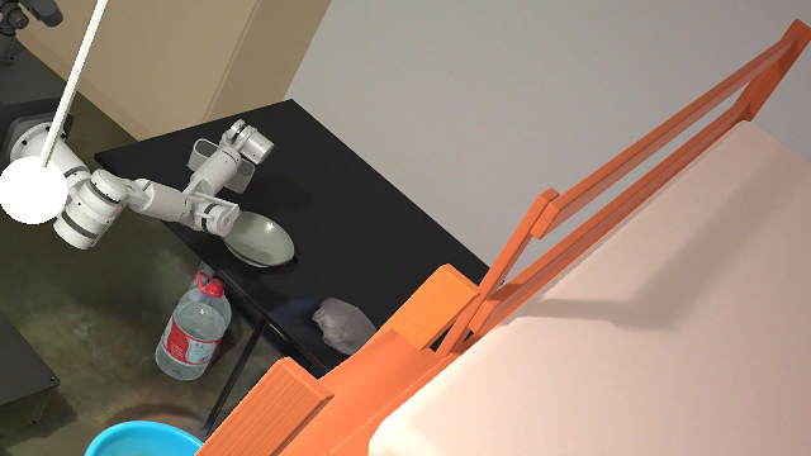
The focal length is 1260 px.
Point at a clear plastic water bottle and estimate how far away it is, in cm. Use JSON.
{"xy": [190, 340], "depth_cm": 378.8}
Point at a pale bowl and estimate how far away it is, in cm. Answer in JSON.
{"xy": [249, 246], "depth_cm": 330.1}
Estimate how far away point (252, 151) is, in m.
3.05
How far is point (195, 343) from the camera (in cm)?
379.5
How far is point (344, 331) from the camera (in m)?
3.18
